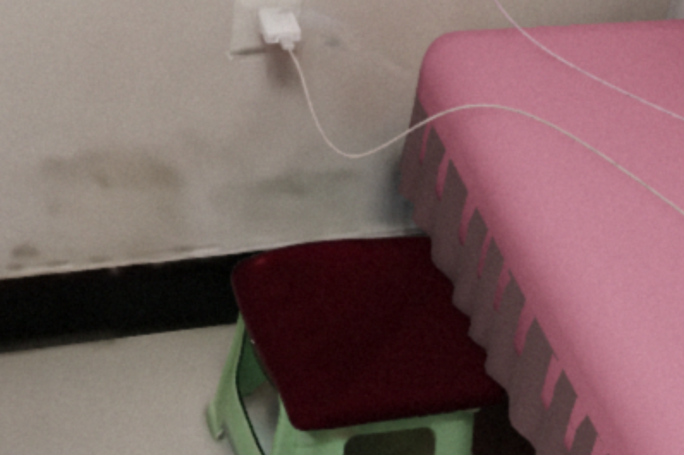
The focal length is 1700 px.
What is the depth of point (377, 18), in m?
2.146
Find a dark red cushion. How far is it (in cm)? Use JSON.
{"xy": [356, 308], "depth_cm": 203.0}
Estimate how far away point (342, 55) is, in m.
2.165
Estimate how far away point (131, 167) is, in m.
2.160
